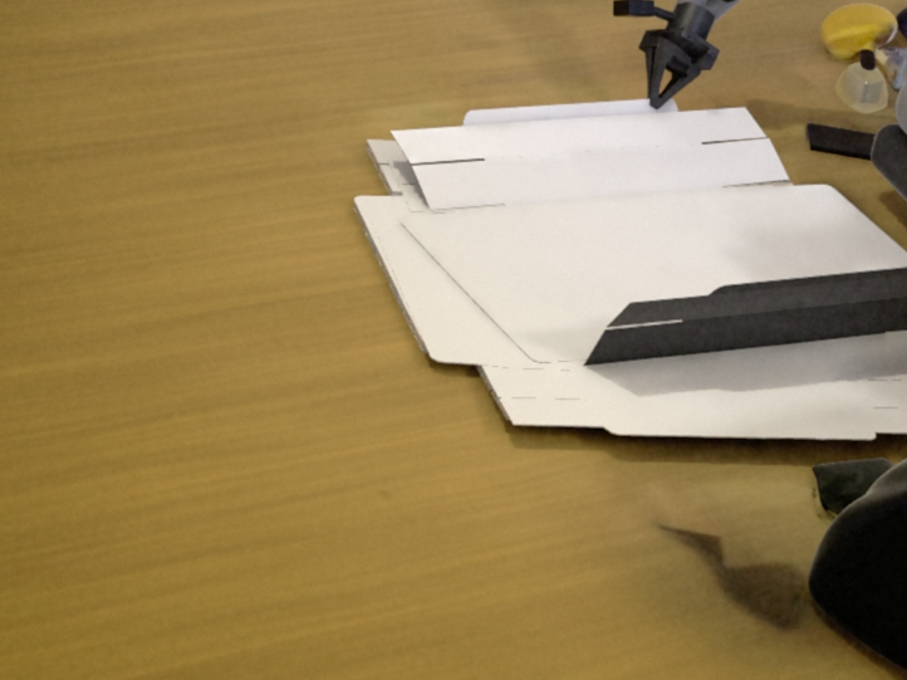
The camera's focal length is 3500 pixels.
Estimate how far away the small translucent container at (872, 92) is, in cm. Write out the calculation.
Physical span ≈ 7.0 cm
Edge pixels: (836, 92), (882, 75)
Span in the image = √((882 - 836)² + (92 - 75)²) = 49 px
Depth = focal length · physical span / span in the image = 3500 · 7.0 / 49 = 500.0 cm
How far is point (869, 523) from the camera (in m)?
3.727
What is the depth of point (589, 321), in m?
4.161
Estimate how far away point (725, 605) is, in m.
3.691
